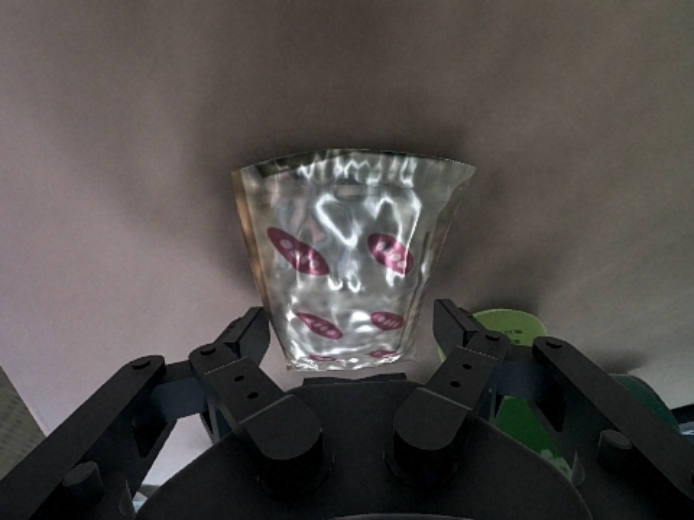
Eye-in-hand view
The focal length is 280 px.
Compared with the fingertips, the spot at (628, 384) sits off to the side by 9 inches to the right.
Projected onto the approach axis, the distance from the fingertips to the spot at (628, 384) comes to 2 inches.
To line the gripper up with the spot at (628, 384) in its own frame, it must move 4 inches down.
You point straight at the spot at (524, 318) after moving 4 inches to the right and 0 inches down.
